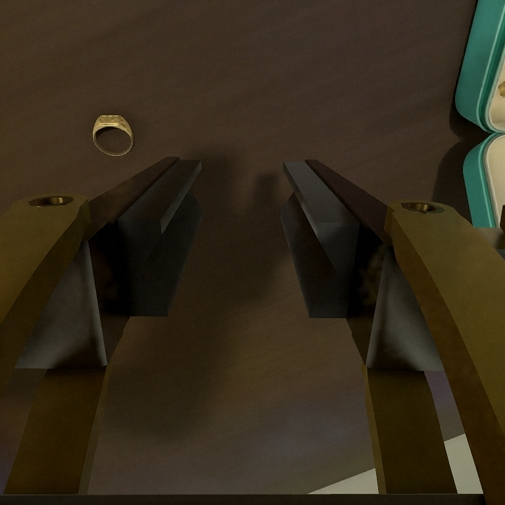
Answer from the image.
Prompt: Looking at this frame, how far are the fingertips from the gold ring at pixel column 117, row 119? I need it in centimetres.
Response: 9.3

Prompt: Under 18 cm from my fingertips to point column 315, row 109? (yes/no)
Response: Yes

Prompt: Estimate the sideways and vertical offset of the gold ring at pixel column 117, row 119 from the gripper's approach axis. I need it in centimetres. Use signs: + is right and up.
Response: (-6.2, 2.0)

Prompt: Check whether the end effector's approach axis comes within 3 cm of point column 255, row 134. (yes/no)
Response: Yes

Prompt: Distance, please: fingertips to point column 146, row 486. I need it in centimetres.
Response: 41.6

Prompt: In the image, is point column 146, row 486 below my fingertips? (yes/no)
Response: Yes

